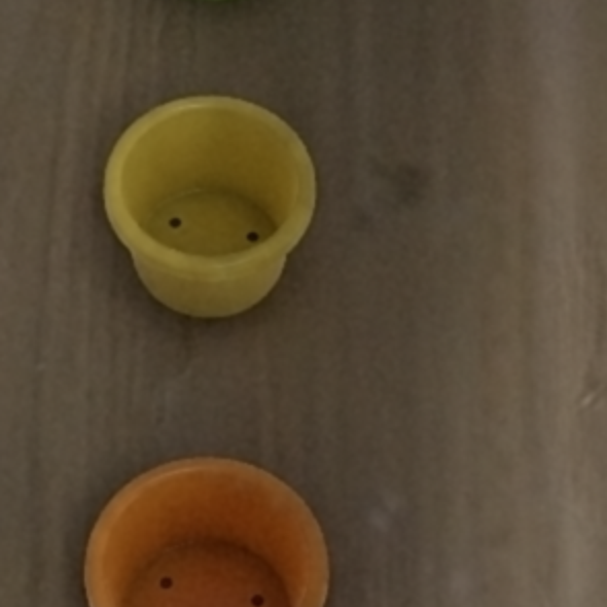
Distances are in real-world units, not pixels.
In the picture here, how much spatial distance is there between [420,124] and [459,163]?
0.016 m

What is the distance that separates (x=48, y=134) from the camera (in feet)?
2.420

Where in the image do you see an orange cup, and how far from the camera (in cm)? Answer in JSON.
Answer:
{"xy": [223, 603], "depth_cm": 66.6}

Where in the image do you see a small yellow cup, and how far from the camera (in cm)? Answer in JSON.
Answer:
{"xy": [215, 229], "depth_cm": 72.1}

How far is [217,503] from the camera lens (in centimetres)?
66.2

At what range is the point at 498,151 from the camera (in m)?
0.740

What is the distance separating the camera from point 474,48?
0.757 meters

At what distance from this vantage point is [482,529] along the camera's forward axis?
68.2 centimetres

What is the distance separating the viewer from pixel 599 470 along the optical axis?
69.2 centimetres

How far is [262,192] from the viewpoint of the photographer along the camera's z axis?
72.0 cm

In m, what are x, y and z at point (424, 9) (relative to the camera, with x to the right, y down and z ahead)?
(0.033, -0.080, 0.763)

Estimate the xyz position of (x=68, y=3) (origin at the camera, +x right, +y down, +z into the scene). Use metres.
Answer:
(-0.064, -0.082, 0.760)

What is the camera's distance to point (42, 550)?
67.5cm
